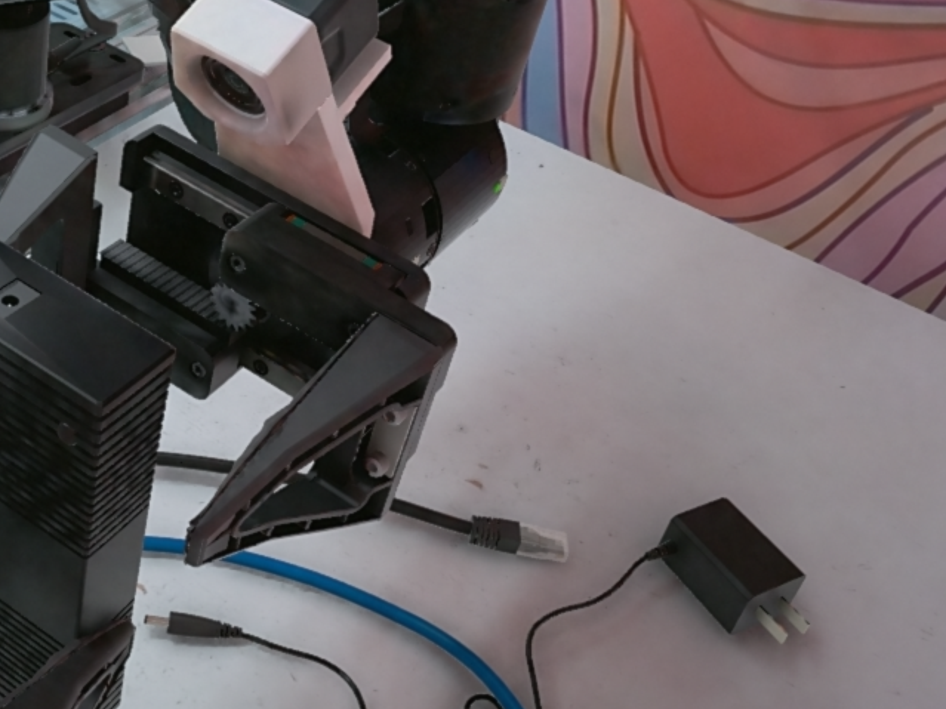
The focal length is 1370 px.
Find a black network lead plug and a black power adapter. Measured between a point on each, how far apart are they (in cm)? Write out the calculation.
Black network lead plug: at (555, 545), depth ≈ 58.2 cm
Black power adapter: at (709, 572), depth ≈ 56.7 cm
Offset across the image ≈ 6.2 cm
Depth offset = 58.2 - 56.7 = 1.5 cm
Total distance = √(offset across the image² + depth offset²) = √(6.2² + 1.5²) = 6.4 cm
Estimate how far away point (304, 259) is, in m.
0.37
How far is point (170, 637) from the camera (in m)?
0.52
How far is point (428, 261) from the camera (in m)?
0.45
